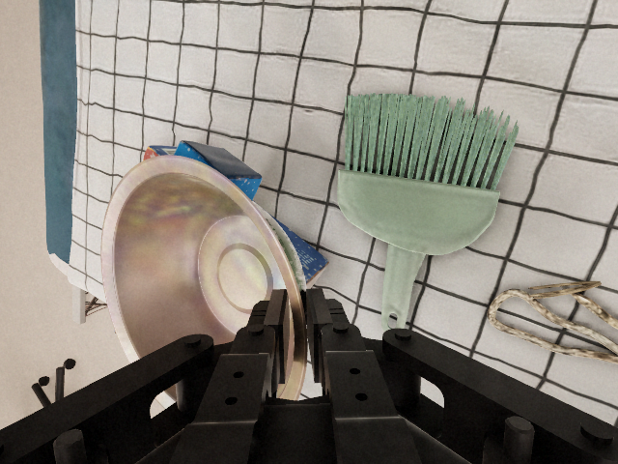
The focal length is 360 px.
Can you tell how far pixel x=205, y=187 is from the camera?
approx. 175 mm

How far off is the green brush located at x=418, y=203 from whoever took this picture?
approx. 266 mm

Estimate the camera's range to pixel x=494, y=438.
approx. 78 mm

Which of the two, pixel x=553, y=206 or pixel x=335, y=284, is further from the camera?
pixel x=335, y=284

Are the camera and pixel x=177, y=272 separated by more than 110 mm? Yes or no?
yes

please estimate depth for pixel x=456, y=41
approx. 242 mm

